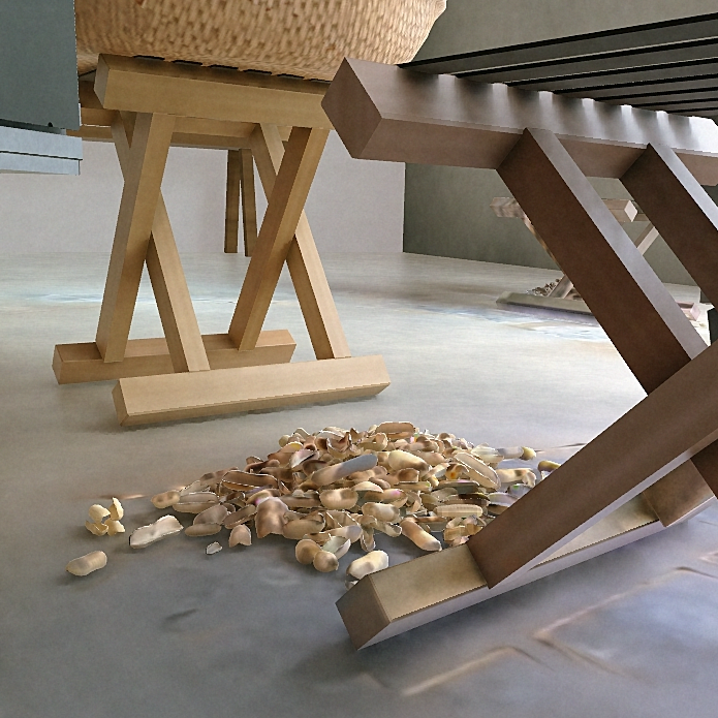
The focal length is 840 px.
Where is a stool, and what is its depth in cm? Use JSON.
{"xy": [233, 360], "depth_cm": 108.1}
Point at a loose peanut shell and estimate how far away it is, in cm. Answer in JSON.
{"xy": [353, 465], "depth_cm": 58.7}
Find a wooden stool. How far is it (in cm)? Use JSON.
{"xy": [656, 141], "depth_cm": 48.4}
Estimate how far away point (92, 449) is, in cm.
72.9
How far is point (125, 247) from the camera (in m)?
0.868
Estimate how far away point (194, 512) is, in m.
0.582
